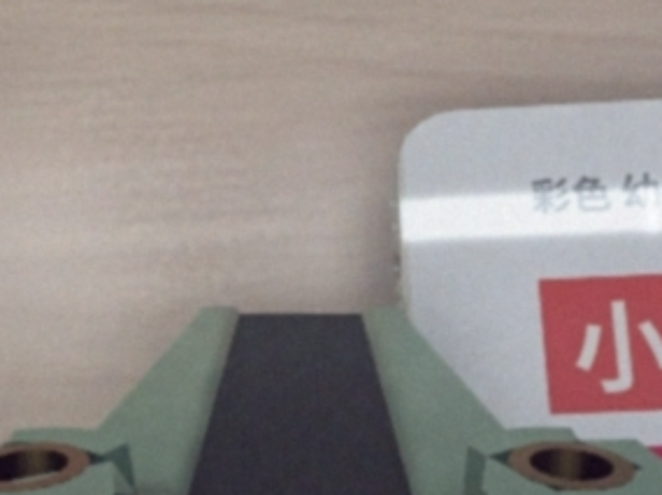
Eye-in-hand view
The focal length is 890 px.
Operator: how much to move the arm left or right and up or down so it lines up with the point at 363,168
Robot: Move 0.8 cm to the right and 2.5 cm up.
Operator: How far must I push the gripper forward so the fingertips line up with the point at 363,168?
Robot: About 2.5 cm, forward only.
